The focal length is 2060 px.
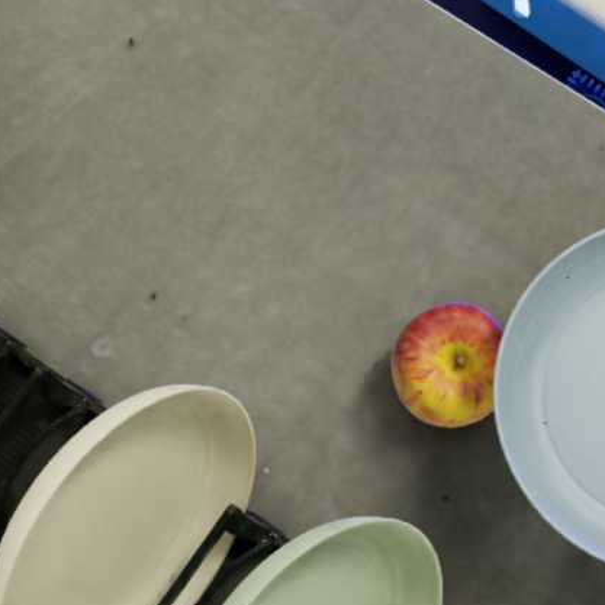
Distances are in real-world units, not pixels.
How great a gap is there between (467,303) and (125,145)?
243mm

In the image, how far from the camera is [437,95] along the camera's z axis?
127.4cm

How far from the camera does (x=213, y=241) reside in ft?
4.149

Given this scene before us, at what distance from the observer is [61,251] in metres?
1.269

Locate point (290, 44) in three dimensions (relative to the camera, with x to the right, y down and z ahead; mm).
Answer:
(-7, -162, 1286)

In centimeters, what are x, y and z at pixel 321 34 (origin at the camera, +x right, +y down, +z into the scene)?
(1.2, -16.8, 128.6)

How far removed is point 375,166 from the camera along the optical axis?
1.268m

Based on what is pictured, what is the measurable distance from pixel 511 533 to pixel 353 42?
1.040 ft

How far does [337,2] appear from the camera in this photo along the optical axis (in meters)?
1.289

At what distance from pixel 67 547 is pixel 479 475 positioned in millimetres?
257

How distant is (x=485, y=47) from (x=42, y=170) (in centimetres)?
28.6

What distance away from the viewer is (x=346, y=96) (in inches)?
50.29

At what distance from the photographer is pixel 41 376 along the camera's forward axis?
1179mm

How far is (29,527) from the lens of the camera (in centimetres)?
104.2

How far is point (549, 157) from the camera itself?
1.262 m

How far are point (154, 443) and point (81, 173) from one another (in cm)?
21.7

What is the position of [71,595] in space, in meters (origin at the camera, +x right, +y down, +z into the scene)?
(-0.128, 0.163, 1.149)
